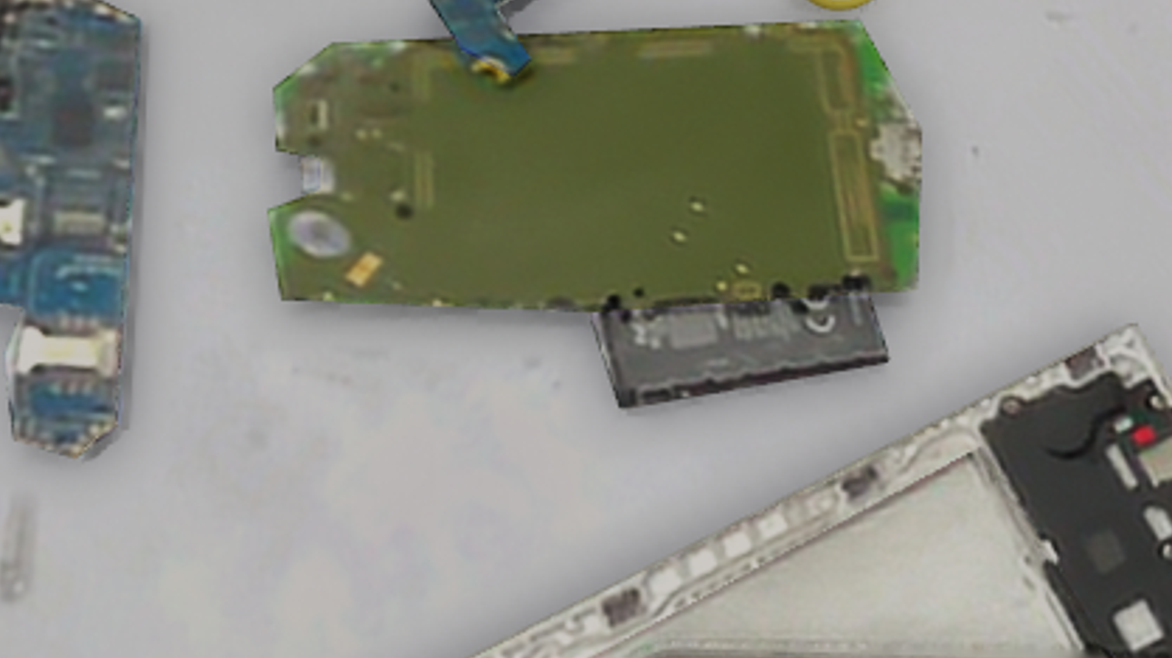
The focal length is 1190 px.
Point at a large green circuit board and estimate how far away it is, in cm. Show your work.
Pixel: (394, 201)
Edge pixels: (301, 184), (921, 156)
Apparent size = sqrt((921 - 301)^2 + (184 - 156)^2) = 621 px
True size ≈ 12.0 cm
Distance = focal length * true size / apparent size = 1190 * 12.0 / 621 = 23.0 cm
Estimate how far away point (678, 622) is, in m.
0.212
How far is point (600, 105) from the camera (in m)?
0.232
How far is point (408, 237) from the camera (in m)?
0.224
